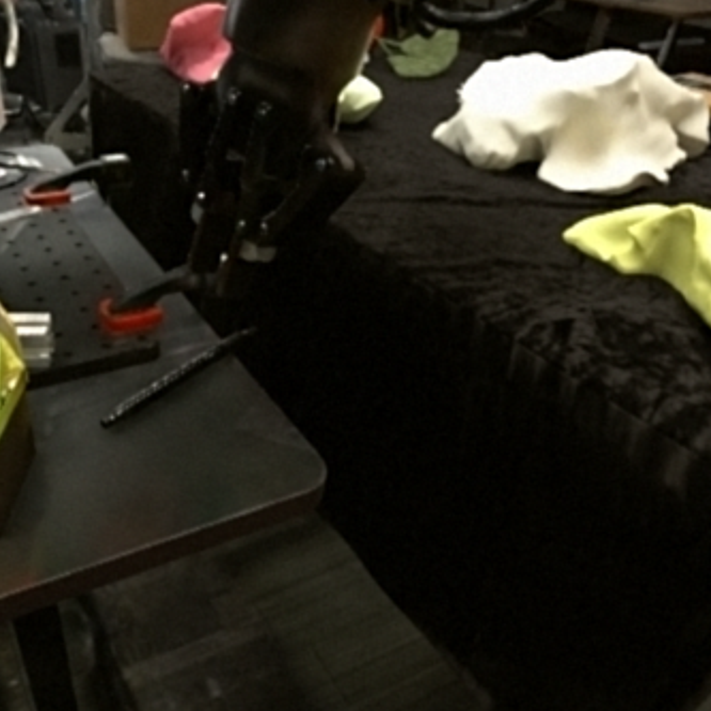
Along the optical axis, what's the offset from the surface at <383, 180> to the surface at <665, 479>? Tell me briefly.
Around -26.0 centimetres, I think.

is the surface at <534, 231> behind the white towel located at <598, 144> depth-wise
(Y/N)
N

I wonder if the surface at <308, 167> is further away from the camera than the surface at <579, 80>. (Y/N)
N

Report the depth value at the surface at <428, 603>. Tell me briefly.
59.0 centimetres from the camera.

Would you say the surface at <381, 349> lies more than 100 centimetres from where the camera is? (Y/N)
N

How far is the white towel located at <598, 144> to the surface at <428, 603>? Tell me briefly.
Somewhere around 44.8 centimetres.

